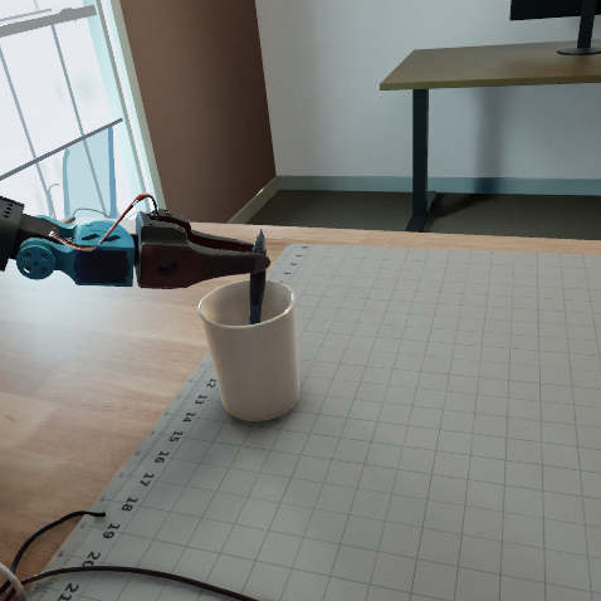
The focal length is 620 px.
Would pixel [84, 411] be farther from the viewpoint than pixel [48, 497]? yes
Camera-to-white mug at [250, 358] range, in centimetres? 48.3 cm
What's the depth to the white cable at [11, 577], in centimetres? 37.7 cm
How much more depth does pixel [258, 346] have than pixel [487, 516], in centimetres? 6.6 cm
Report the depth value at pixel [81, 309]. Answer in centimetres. 73.7 cm
